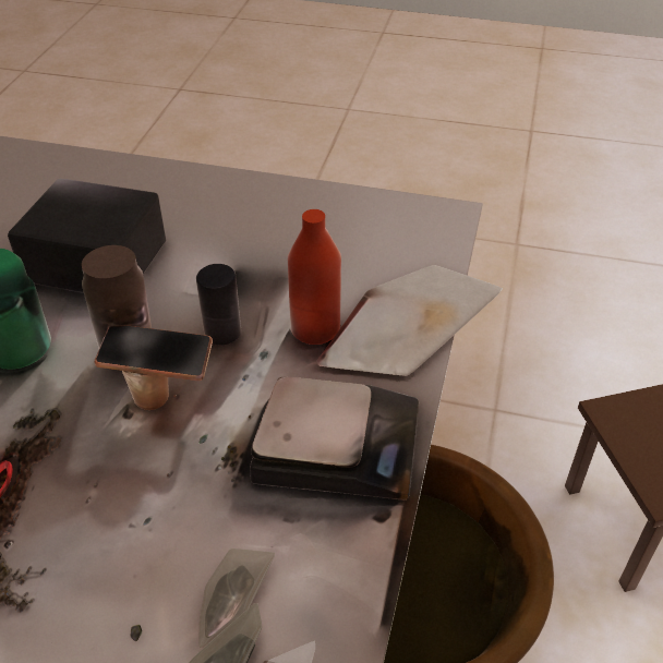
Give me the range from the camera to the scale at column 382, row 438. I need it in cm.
116.1
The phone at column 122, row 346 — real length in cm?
16.2
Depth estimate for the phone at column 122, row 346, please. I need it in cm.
120.5
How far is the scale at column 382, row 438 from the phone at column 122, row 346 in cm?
39.9
